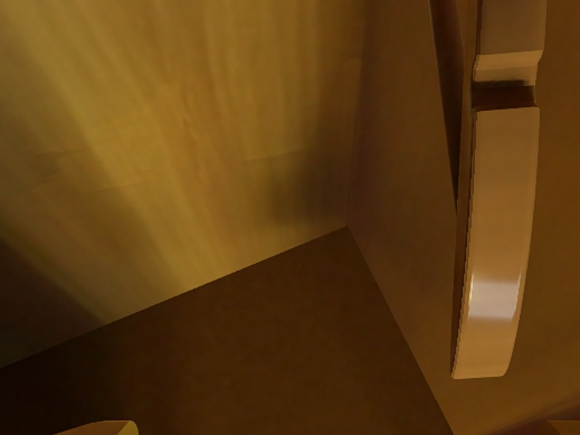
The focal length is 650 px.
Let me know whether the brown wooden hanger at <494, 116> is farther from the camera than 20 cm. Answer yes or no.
no
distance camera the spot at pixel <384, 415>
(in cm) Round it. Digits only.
114
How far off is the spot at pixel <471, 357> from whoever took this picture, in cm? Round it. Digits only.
16
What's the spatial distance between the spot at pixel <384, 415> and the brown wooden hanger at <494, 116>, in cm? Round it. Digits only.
108
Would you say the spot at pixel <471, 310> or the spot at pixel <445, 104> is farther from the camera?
spot at pixel <445, 104>
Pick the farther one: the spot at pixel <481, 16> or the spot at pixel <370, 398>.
spot at pixel <370, 398>
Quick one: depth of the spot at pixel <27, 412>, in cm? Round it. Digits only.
117
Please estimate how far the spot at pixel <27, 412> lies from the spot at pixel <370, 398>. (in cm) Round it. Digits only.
61
